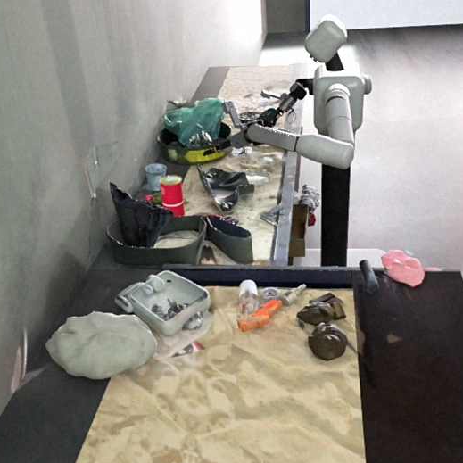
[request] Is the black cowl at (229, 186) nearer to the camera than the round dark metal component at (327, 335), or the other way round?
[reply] The round dark metal component
